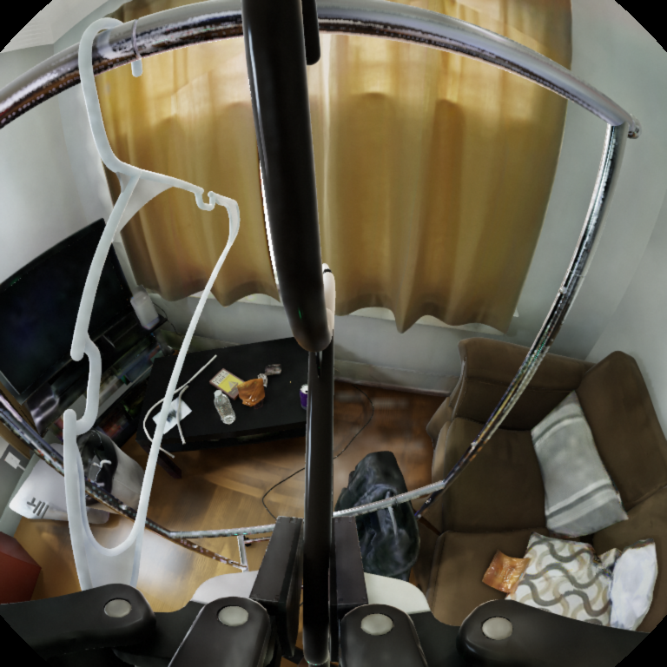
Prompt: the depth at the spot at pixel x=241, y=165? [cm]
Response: 104.5 cm

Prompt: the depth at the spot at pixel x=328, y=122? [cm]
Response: 85.6 cm

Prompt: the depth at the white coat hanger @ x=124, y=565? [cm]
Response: 9.4 cm

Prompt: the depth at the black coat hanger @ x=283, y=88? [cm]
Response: 2.4 cm

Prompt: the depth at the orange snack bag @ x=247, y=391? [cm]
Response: 127.3 cm

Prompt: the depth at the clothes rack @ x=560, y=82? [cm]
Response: 11.8 cm

